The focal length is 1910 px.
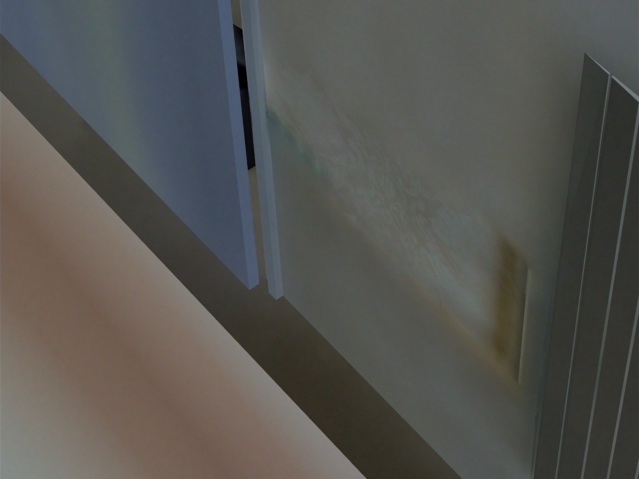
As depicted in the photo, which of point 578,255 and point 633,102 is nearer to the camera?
point 633,102

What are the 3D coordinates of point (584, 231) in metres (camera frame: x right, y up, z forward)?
(0.507, 0.015, 3.652)

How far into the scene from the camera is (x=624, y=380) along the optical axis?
383.7cm

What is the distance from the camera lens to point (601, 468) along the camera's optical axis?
4145 millimetres

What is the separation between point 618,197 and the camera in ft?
11.380

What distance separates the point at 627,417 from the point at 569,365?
18.5 centimetres

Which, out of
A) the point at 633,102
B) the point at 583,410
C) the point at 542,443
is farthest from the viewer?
the point at 542,443

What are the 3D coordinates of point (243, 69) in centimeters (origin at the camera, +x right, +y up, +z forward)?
(-21.1, 47.4, 531.3)

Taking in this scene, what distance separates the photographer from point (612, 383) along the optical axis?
3883 millimetres

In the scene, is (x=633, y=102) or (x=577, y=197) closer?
(x=633, y=102)

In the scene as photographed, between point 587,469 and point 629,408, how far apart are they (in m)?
0.378

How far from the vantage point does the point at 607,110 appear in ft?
10.966

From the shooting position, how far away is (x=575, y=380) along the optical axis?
4.033 m

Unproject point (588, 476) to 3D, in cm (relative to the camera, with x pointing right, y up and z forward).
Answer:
(59.7, -52.5, 422.7)

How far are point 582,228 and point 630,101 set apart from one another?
0.447 metres

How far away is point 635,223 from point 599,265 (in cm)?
22.5

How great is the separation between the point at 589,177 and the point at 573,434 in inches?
33.71

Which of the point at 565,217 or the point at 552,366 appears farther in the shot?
the point at 552,366

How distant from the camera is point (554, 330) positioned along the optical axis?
3.993 metres

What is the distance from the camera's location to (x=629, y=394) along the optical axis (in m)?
3.840

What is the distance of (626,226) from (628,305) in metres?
0.214

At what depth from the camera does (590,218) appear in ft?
11.841

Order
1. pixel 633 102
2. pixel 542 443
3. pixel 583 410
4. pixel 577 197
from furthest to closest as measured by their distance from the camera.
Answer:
1. pixel 542 443
2. pixel 583 410
3. pixel 577 197
4. pixel 633 102
